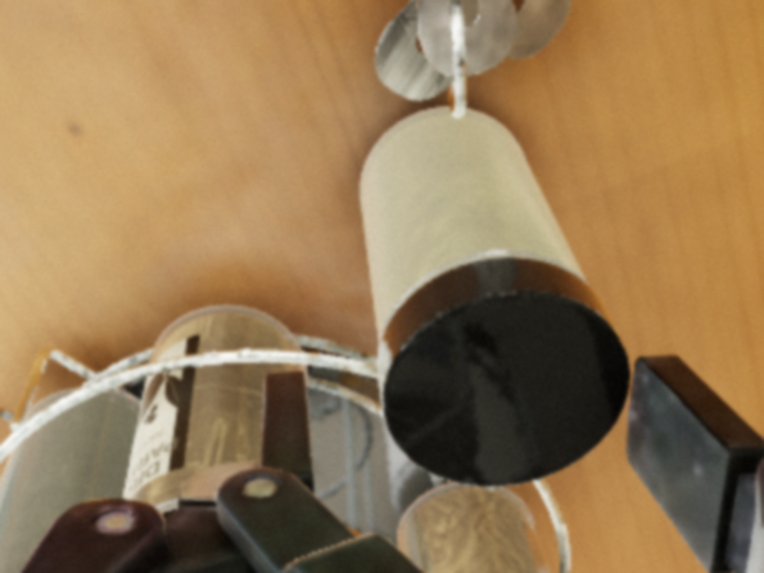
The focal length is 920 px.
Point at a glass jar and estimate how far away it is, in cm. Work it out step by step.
Pixel: (448, 170)
Edges: (365, 235), (540, 189)
Apparent size = √((540 − 365)² + (235 − 189)²) = 181 px
Real size ≈ 4.0 cm
Distance from the camera = focal length × real size / apparent size = 920 × 4.0 / 181 = 20.3 cm
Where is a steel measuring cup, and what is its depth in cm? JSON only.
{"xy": [436, 15], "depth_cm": 18.5}
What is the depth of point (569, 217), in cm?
24.8
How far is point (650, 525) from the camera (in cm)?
31.7
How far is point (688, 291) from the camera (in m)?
0.262
